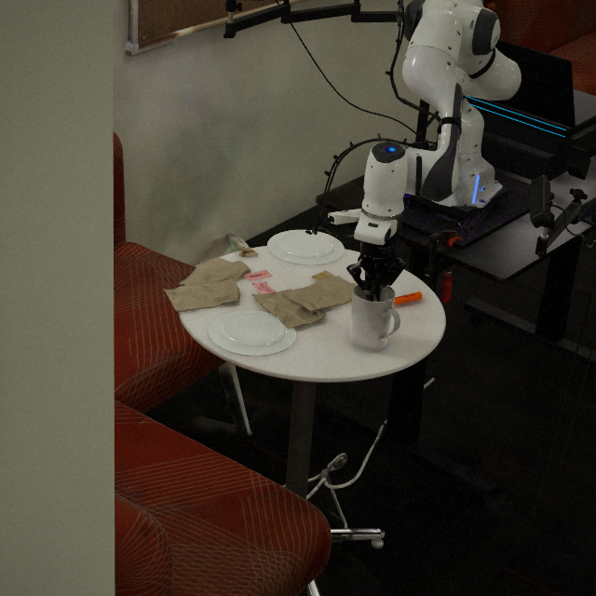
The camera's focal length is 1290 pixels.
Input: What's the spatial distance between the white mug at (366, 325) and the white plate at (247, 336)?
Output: 0.26 meters
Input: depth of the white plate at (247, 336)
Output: 2.75 meters
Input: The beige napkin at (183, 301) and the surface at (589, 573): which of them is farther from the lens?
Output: the surface at (589, 573)
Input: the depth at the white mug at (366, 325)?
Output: 2.73 meters
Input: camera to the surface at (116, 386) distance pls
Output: 3.06 meters
